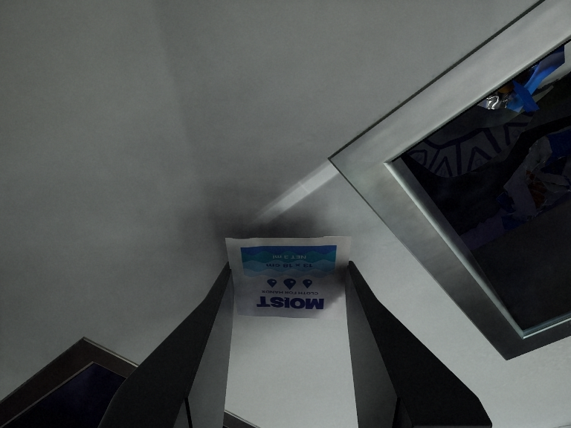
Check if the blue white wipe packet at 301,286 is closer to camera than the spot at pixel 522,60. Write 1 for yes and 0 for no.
0
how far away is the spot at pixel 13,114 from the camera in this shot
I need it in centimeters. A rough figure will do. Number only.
14
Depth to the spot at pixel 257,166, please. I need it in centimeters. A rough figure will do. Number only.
15
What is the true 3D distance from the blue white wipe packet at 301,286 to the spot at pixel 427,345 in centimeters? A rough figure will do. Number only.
11
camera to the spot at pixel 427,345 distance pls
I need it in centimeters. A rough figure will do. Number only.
23
